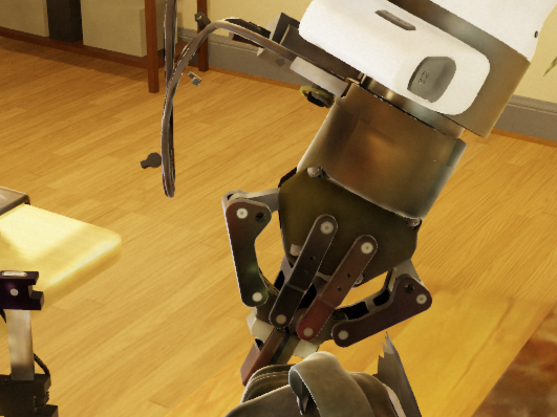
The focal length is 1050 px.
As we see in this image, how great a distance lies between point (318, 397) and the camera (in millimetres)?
410

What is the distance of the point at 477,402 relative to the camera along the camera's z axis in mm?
2288

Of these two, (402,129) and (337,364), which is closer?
(337,364)

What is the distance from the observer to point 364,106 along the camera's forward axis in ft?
1.746

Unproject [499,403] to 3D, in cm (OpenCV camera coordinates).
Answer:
(21.5, 19.0, 101.1)

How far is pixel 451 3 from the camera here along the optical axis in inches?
19.92

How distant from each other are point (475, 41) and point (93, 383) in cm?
197.4

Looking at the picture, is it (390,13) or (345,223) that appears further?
(345,223)

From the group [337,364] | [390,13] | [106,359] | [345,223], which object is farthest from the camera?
[106,359]

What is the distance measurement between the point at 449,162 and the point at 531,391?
0.553m

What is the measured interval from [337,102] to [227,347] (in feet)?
6.487

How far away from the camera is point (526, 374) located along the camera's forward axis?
105.4cm

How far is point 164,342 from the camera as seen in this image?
2509mm

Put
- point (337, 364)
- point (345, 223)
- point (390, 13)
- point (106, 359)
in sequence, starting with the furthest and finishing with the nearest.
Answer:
point (106, 359), point (345, 223), point (390, 13), point (337, 364)

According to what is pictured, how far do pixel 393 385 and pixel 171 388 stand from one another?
1.886 meters

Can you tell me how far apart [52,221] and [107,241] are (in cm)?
7.0

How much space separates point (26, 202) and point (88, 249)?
128 millimetres

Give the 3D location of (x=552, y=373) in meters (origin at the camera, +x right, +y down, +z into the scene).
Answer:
(0.279, 0.168, 1.055)

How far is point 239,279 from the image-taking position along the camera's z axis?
560 mm

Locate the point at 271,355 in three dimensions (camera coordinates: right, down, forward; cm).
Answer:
(-0.4, 8.1, 57.8)

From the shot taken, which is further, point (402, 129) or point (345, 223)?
point (345, 223)

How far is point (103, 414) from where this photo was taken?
2259 mm

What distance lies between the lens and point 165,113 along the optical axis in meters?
0.606
